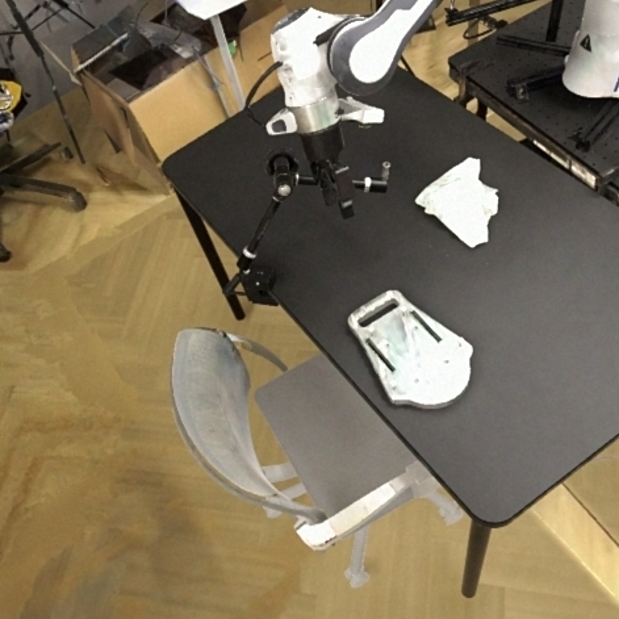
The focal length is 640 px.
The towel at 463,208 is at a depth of 1.45 meters.
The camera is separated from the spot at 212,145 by 1.79 meters.
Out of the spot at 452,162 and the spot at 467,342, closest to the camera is the spot at 467,342.
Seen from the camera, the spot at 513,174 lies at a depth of 1.54 meters.
